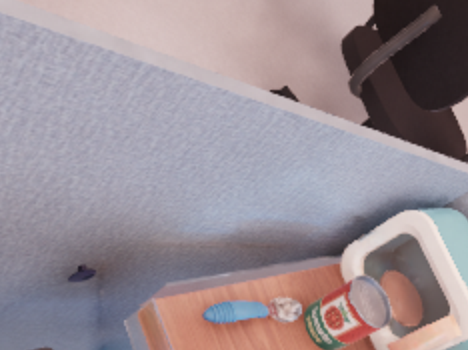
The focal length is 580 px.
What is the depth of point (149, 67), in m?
0.42
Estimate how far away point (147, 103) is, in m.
0.46
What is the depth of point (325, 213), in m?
0.72
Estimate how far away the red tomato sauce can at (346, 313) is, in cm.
68.8
